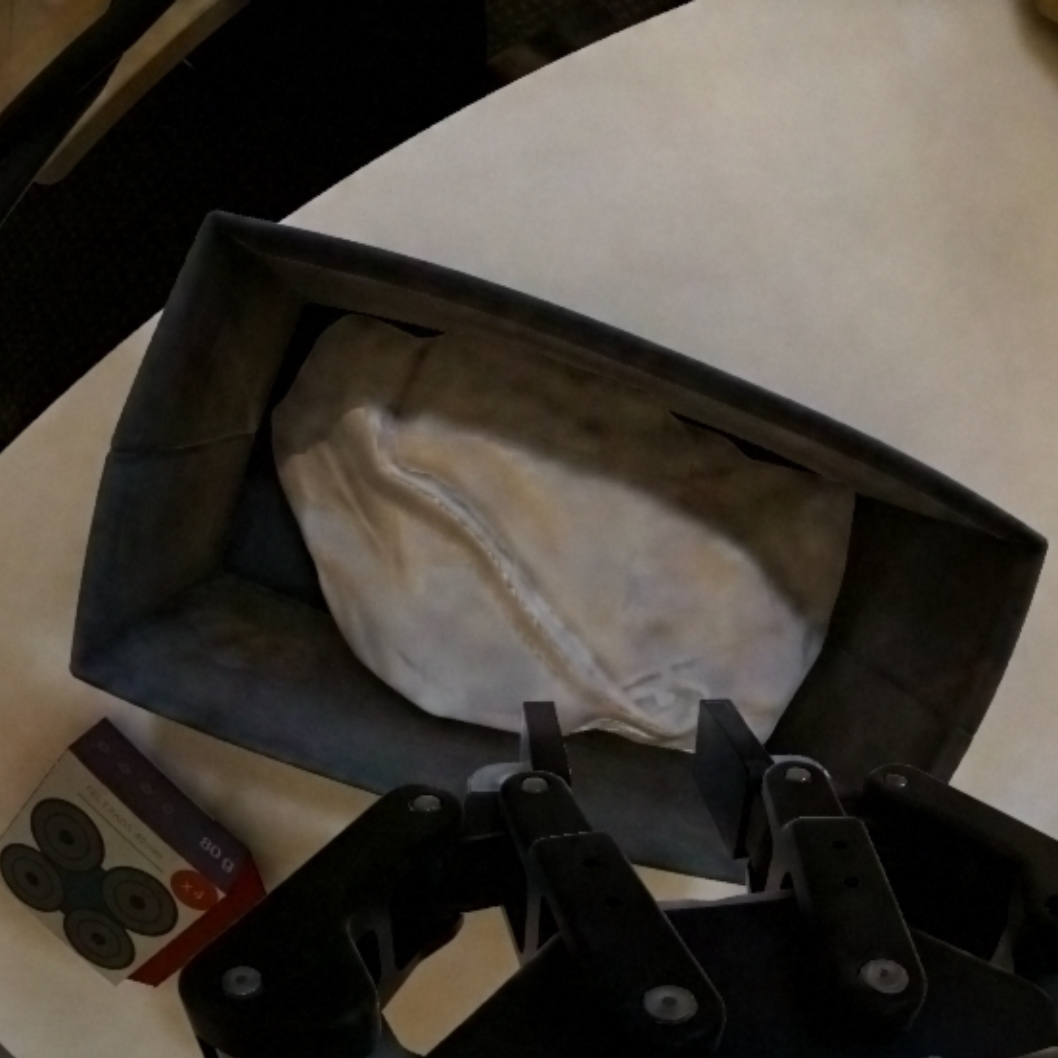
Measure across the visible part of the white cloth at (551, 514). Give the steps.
True span ~ 13.3 cm
Edges: (488, 726), (594, 374)
Span in pixels = sqrt((594 - 488)**2 + (726 - 374)**2) = 368 px
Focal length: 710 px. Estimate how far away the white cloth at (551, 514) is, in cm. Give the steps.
Distance = focal length * true span / span in pixels = 710 * 13.3 / 368 = 25.7 cm
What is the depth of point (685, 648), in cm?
26.8
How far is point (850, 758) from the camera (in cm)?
25.4
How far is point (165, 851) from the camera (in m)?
0.306
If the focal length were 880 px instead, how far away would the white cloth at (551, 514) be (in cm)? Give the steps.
Distance = focal length * true span / span in pixels = 880 * 13.3 / 368 = 31.8 cm
